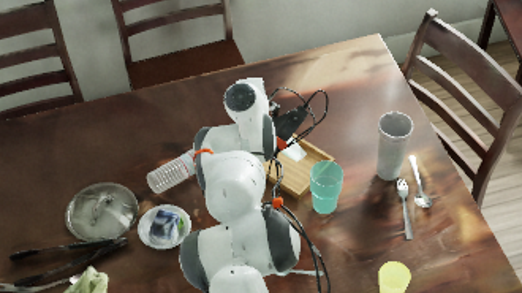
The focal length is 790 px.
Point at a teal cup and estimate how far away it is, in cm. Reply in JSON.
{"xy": [329, 181], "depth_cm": 210.8}
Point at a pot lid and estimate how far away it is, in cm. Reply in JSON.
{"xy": [102, 208], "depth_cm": 211.1}
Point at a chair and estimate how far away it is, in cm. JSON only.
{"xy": [173, 60], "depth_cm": 287.7}
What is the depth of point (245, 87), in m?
1.71
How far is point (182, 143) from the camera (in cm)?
226.6
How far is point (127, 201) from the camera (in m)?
2.13
